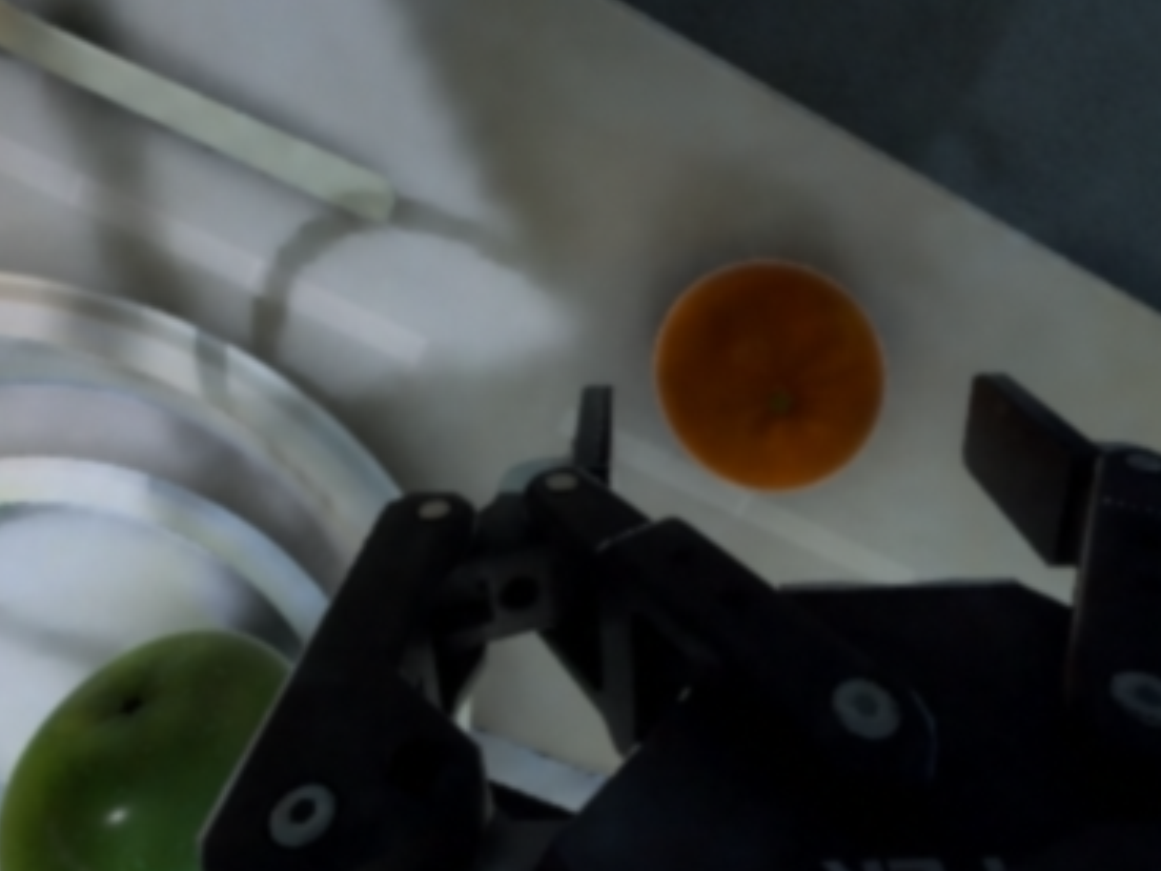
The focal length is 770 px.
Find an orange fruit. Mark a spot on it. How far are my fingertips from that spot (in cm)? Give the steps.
Where the fingertips would meet: pixel (785, 409), depth ≈ 17.1 cm
Orange fruit: pixel (771, 370), depth ≈ 15.8 cm
Ahead = object depth - fingertip depth = 15.8 - 17.1 = -1.3 cm
Right of the fingertips ≈ -0.5 cm
Down from the fingertips ≈ -0.9 cm
Distance = sqrt(ahead^2 + right^2 + down^2) = sqrt((-1.3)^2 + (-0.5)^2 + (-0.9)^2) = 1.7 cm
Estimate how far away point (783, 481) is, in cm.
16.7
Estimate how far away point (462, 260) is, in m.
0.19
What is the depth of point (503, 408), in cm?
20.7
